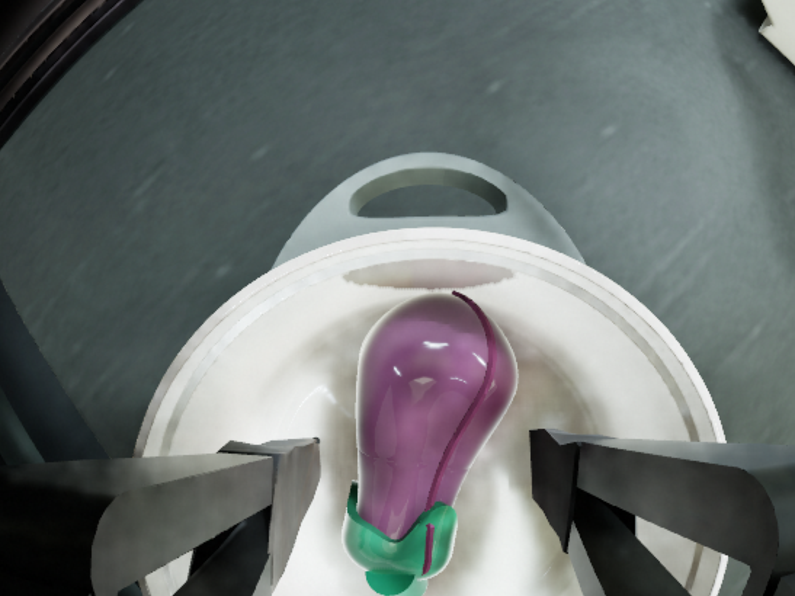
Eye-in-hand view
(1) How much should the claw move across and up or down to aim at pixel <525, 553>?
Options: right: 0.031 m, then down: 0.040 m | left: 0.031 m, then down: 0.040 m | left: 0.031 m, then up: 0.040 m | right: 0.031 m, then up: 0.040 m
Solution: right: 0.031 m, then down: 0.040 m
(2) If I wanted my jaws lined up with pixel <5, 420>, how far would I slide sideways?
Options: left: 0.157 m | right: 0.157 m
Solution: left: 0.157 m
(3) left or right of the jaws: pixel <618, 63>
Options: left | right
Solution: right
(4) Given the gripper's current pointing direction, how far ahead of the fingertips is pixel <5, 420>?
Options: 0.023 m | 0.012 m
Solution: 0.023 m
(5) Robot self-check: advance 0.11 m in gripper direction; still short of pixel <618, 63>?
Options: Yes | No
Solution: No
(6) tcp to pixel <525, 553> along the approach axis, how far
Solution: 0.009 m.
